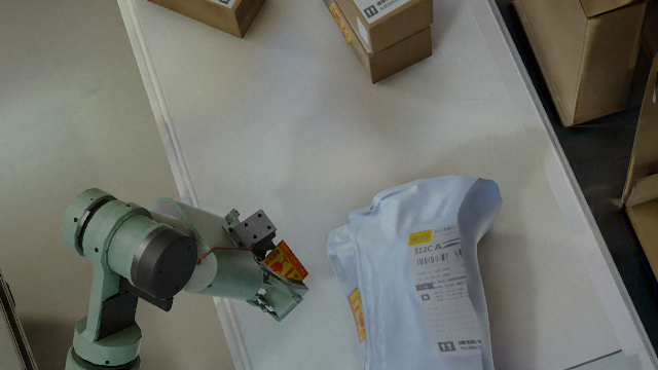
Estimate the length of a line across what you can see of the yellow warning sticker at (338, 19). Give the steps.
Physical span ≈ 5.0 cm
Opposite edges: (331, 3), (350, 42)
Apparent span = √((350 - 331)² + (42 - 3)²) = 43 px
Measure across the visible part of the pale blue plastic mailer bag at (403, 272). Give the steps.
Physical span ≈ 15.4 cm
Opposite edges: (334, 272), (480, 272)
Apparent span = 480 - 334 = 146 px
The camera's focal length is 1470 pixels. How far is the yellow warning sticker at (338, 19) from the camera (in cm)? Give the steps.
Depth = focal length × physical span / apparent span = 1470 × 5.0 / 43 = 170.9 cm
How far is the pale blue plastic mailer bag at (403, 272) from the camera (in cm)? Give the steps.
Depth = focal length × physical span / apparent span = 1470 × 15.4 / 146 = 155.1 cm
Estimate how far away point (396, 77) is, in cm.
167.3
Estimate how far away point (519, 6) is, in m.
1.655
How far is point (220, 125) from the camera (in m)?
1.667
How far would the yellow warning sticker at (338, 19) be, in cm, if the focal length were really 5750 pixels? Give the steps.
Depth = focal length × physical span / apparent span = 5750 × 5.0 / 43 = 668.6 cm
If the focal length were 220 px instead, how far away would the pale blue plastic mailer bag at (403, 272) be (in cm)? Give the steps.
Depth = focal length × physical span / apparent span = 220 × 15.4 / 146 = 23.2 cm
